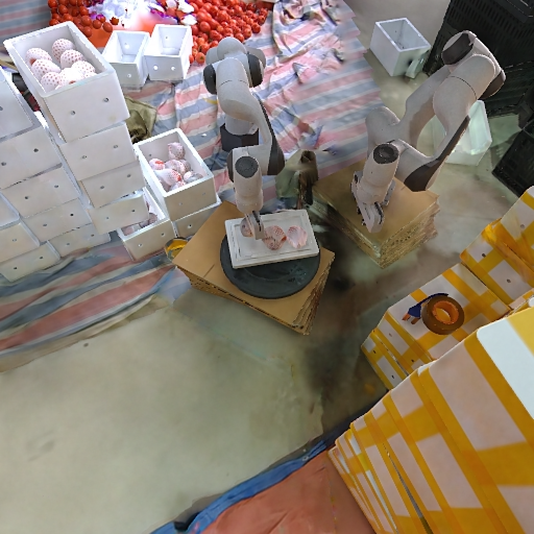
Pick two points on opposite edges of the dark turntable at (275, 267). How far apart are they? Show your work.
Real size ~ 36.4 cm
Edge pixels: (222, 267), (318, 267)
Size in the image = 318 - 222 = 96 px
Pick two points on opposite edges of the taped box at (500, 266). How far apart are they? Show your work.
Real size ~ 22.1 cm
Edge pixels: (479, 234), (521, 296)
Size in the image = sqrt((521 - 479)**2 + (296 - 234)**2) = 75 px
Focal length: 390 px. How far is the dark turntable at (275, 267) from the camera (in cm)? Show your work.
Distance from the camera = focal length * real size / size in the image = 390 * 36.4 / 96 = 147.9 cm
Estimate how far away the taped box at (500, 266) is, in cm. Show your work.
Distance from the camera = focal length * real size / size in the image = 390 * 22.1 / 75 = 114.9 cm
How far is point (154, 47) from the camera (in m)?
2.347
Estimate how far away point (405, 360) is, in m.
1.264
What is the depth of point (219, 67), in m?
1.271
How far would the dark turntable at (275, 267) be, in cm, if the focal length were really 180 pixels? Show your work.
Distance from the camera = focal length * real size / size in the image = 180 * 36.4 / 96 = 68.2 cm
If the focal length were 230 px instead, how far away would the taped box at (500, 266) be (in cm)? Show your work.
Distance from the camera = focal length * real size / size in the image = 230 * 22.1 / 75 = 67.8 cm
